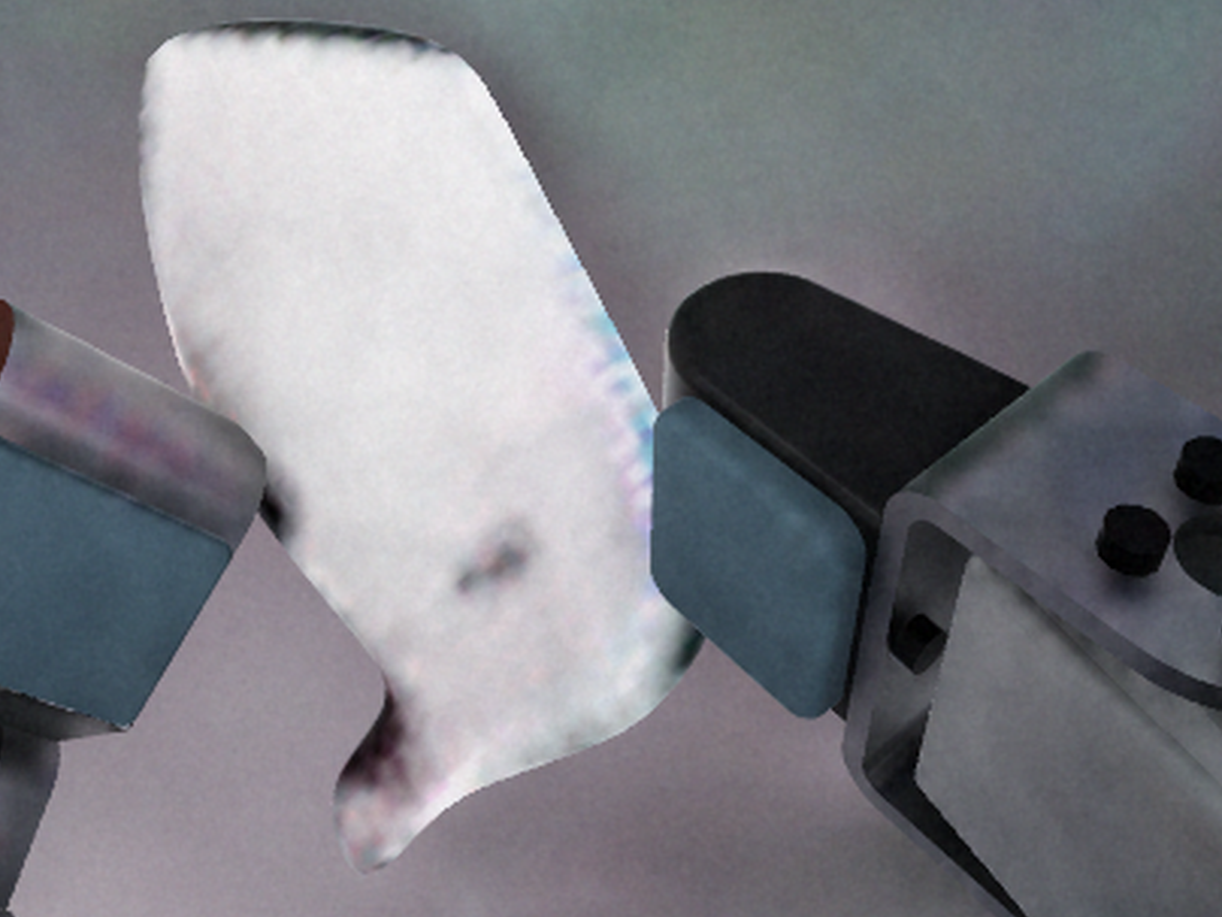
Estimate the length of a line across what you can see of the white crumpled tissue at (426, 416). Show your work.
Physical size ~ 6.7 cm
Edges: (295, 18), (542, 765)
Size in pixels = sqrt((542 - 295)**2 + (765 - 18)**2) = 787 px
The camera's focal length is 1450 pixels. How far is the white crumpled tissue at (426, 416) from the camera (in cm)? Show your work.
Distance from the camera = focal length * physical size / size in pixels = 1450 * 6.7 / 787 = 12.3 cm
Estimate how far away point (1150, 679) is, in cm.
8.0
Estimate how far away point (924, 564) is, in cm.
9.6
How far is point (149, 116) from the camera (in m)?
0.127
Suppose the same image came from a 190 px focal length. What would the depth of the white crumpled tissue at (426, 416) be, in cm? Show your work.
Distance from the camera = focal length * physical size / size in pixels = 190 * 6.7 / 787 = 1.6 cm
